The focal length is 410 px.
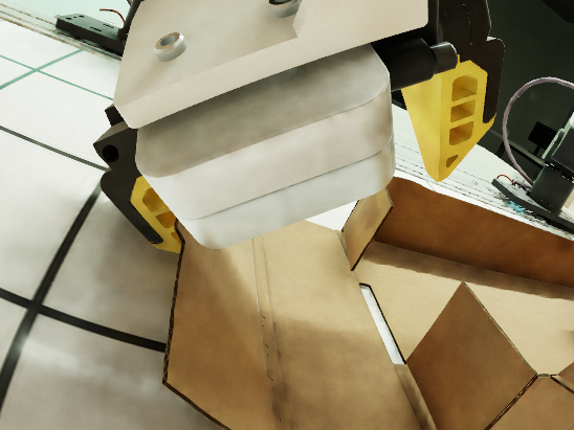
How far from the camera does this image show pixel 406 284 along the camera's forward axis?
0.22 m

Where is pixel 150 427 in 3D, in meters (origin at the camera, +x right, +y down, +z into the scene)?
(-0.040, 0.059, 0.099)

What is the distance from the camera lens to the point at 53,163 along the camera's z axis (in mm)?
179

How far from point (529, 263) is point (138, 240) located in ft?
0.94

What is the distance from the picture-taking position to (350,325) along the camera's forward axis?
168 millimetres

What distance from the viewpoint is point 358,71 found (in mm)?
58

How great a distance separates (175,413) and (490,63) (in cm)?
15.1

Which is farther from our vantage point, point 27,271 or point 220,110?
point 27,271

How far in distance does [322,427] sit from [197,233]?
81 mm

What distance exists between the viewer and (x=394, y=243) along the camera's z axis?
25.6cm

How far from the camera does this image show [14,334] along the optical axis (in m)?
0.10

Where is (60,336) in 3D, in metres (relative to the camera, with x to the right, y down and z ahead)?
(-0.071, 0.039, 0.109)

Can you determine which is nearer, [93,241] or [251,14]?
[251,14]

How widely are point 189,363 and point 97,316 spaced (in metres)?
0.06

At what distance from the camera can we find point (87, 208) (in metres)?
0.17

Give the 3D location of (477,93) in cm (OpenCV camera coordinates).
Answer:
(6.8, -4.4, 13.0)

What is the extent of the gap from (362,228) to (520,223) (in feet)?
0.46

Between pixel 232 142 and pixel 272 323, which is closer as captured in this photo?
pixel 232 142

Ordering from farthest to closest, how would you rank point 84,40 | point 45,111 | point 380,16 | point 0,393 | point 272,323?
1. point 84,40
2. point 45,111
3. point 272,323
4. point 0,393
5. point 380,16

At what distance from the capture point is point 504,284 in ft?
0.88

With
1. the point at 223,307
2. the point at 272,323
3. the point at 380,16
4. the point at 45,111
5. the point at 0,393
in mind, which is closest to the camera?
the point at 380,16

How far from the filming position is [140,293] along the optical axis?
141 mm

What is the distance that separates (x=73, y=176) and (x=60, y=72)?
14.9cm
